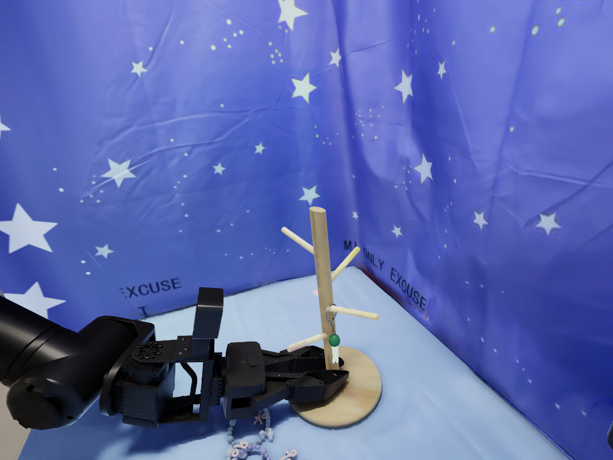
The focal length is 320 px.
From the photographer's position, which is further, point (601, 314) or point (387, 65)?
point (387, 65)

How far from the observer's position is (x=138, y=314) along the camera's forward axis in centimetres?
66.5

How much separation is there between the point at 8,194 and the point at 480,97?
26.02 inches

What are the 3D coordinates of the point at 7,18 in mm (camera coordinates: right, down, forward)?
(-363, -258, 409)

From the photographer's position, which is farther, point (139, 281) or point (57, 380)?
point (139, 281)

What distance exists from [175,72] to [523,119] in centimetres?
47.1

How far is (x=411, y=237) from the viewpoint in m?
0.570

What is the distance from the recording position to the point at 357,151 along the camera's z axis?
2.017 feet

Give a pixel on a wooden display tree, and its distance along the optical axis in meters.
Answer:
[363, 395], 0.445 meters

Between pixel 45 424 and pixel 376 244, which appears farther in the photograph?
pixel 376 244

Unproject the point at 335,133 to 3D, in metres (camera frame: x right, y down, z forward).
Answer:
(0.061, -0.200, 0.656)

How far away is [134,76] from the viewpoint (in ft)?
1.555

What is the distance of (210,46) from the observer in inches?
19.69

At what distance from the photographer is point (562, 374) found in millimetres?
333

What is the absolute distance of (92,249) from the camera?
0.568 meters

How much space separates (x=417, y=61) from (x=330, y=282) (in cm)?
33.2

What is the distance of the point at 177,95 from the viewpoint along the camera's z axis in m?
0.507

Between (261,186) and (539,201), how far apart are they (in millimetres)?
464
